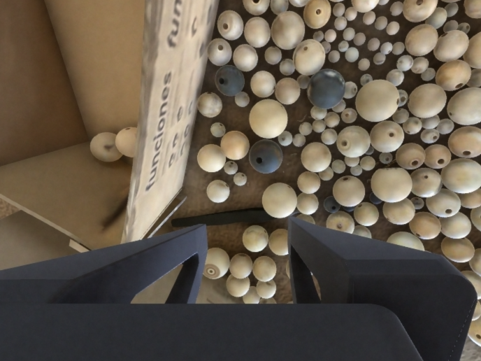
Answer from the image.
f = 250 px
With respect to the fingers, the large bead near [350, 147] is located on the right.
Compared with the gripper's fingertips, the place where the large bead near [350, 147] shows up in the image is higher.
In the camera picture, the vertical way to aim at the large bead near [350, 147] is up.
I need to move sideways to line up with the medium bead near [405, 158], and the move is 4.6 inches right.
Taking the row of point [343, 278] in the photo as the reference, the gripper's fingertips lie above it.
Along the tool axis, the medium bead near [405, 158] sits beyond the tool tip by 3.4 inches.
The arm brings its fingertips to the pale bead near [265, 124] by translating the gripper 0.3 inches right, 1.6 inches up and 3.4 inches forward.
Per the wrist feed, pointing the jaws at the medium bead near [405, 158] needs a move up.
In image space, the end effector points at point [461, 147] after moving up.
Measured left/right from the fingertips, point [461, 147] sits 6.0 inches right.
